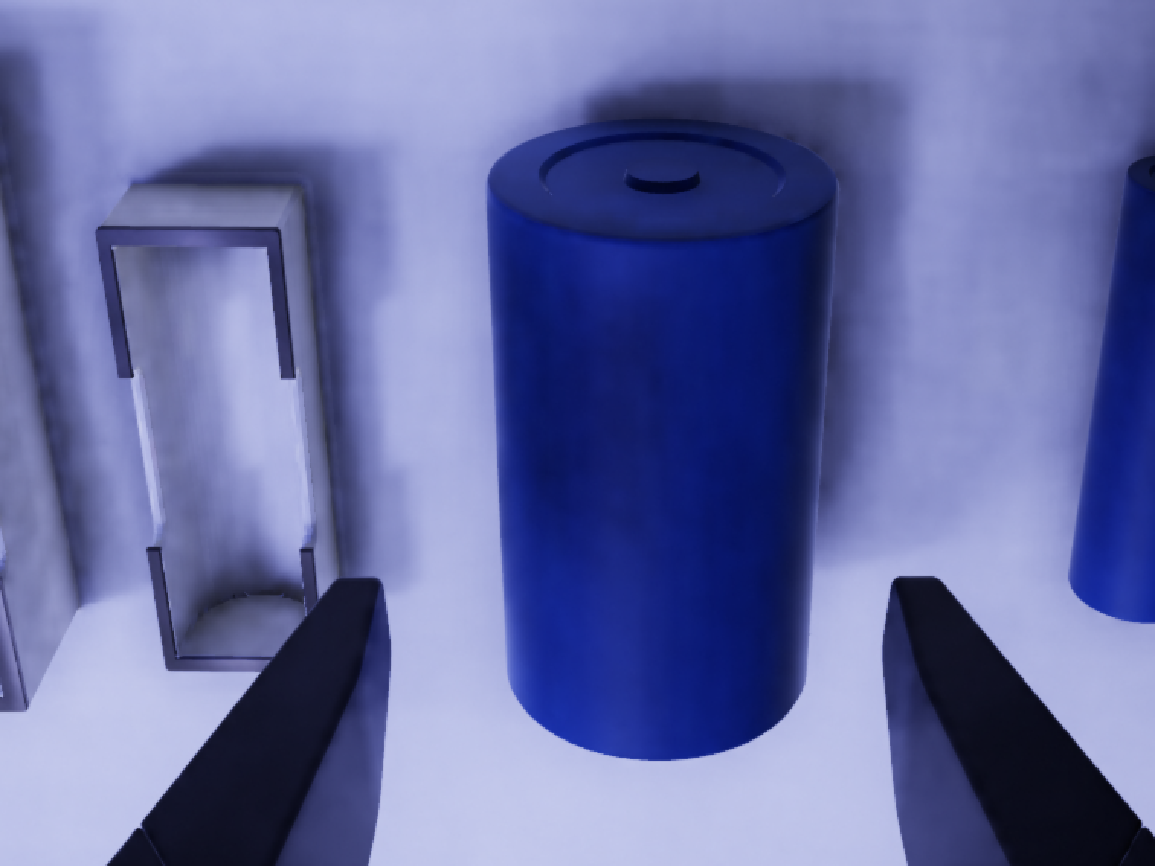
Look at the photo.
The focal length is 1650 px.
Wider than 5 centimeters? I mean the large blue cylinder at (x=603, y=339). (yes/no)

no

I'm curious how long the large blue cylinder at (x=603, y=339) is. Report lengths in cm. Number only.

6.5

